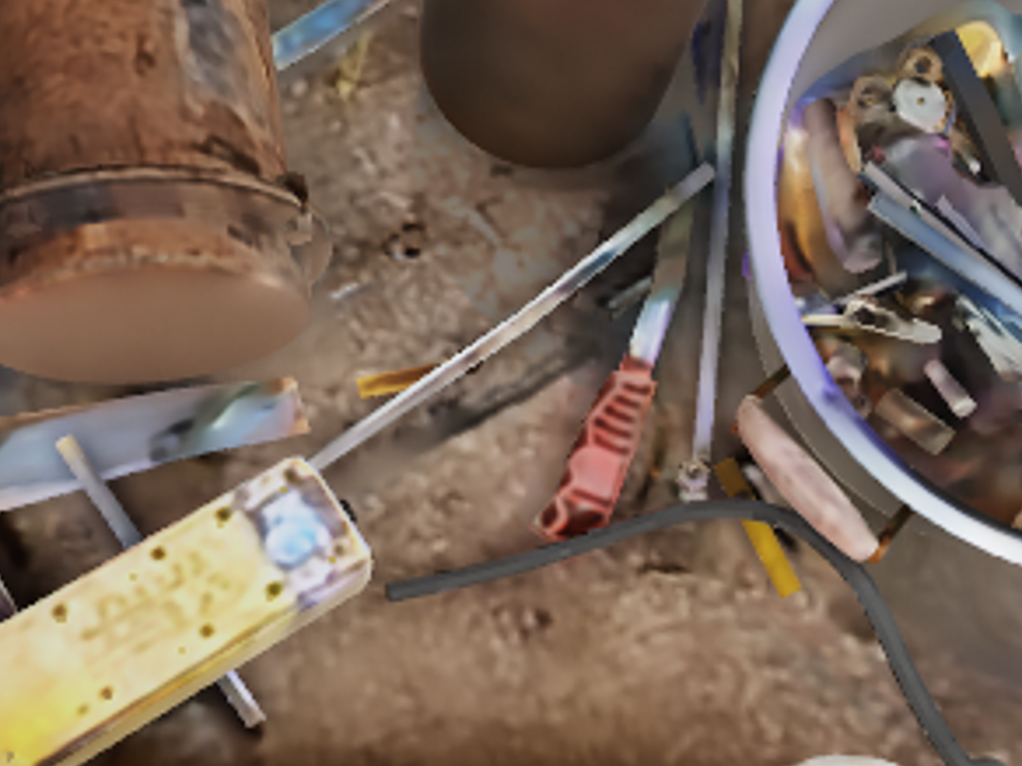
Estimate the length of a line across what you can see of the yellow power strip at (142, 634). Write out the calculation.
Real size ≈ 6.4 cm
Opposite edges: (101, 566), (181, 699)
Size in the image = √((181 - 101)² + (699 - 566)²) = 155 px
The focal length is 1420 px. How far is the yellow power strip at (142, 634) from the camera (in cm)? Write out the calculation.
Depth = focal length · real size / size in the image = 1420 · 6.4 / 155 = 58.6 cm
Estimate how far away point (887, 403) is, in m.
0.603
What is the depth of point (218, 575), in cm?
59.4
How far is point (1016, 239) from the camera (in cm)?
63.2
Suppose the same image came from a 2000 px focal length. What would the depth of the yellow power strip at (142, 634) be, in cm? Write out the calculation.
Depth = focal length · real size / size in the image = 2000 · 6.4 / 155 = 82.6 cm
